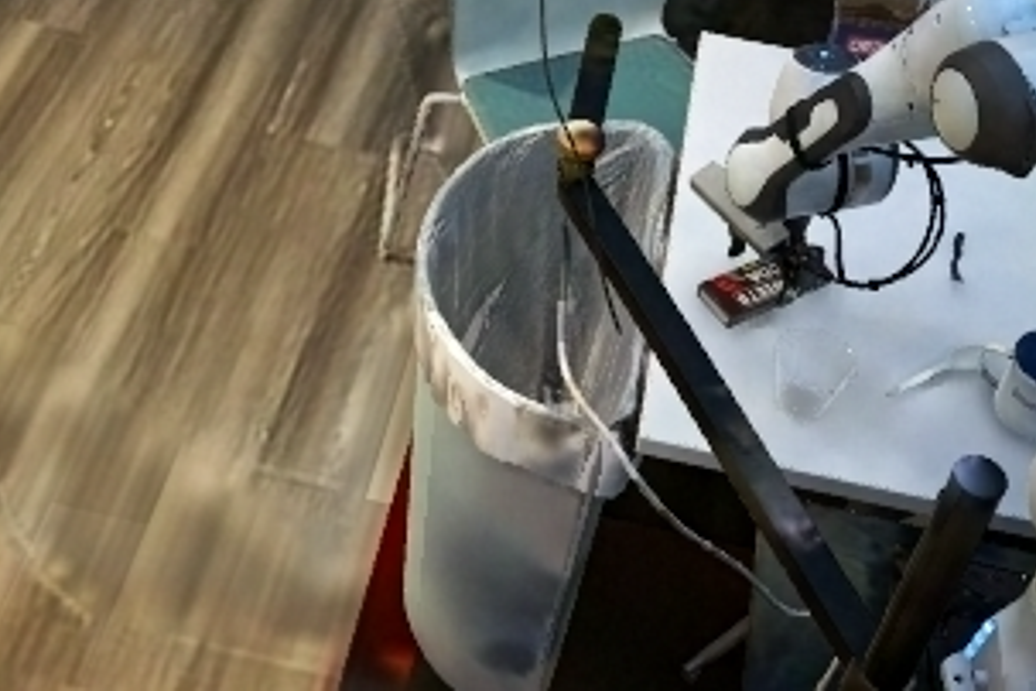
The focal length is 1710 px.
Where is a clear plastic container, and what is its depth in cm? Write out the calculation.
Location: (805, 364)
Edge pixels: (815, 328), (815, 416)
Apparent size = 416 − 328 = 88 px
True size ≈ 10.0 cm
Depth = focal length × true size / apparent size = 1710 × 10.0 / 88 = 194.3 cm
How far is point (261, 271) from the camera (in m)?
2.988
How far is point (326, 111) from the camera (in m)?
3.314
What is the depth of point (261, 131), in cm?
325.2
